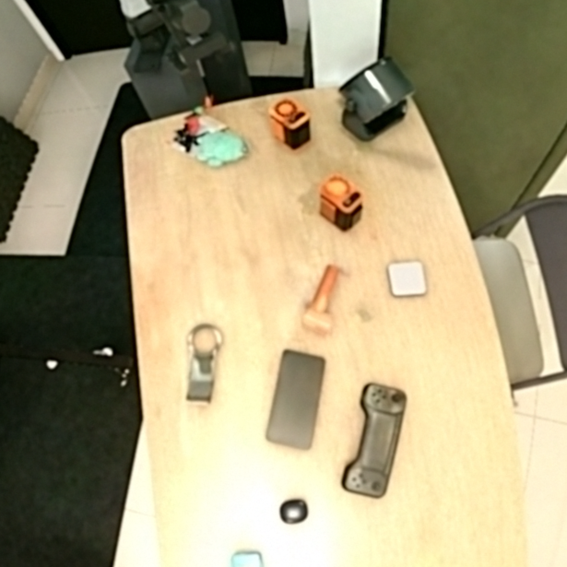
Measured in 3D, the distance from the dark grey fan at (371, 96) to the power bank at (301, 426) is 66.1 centimeters.
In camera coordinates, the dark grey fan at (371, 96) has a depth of 90.4 centimeters.
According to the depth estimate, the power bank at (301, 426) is 79.3 centimeters from the camera.
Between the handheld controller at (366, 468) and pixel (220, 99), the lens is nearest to the handheld controller at (366, 468).
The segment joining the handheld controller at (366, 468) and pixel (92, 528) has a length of 120.9 centimeters.
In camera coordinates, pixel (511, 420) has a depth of 79.3 centimeters.
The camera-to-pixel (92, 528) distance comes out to 140.7 centimeters.
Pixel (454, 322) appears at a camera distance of 86.8 centimeters.
